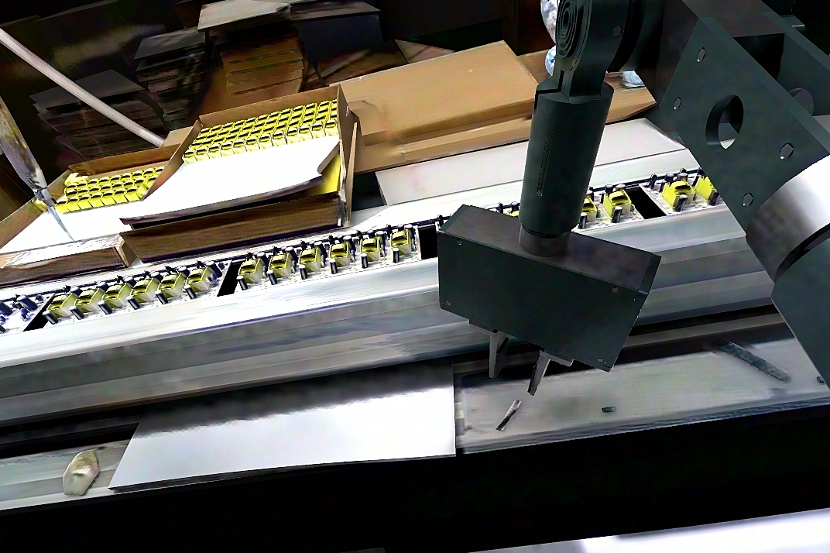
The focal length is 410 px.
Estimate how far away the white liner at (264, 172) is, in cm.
56.0
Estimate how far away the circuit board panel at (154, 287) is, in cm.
48.2
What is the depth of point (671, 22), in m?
0.172
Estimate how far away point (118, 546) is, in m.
1.118
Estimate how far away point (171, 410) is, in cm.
53.9
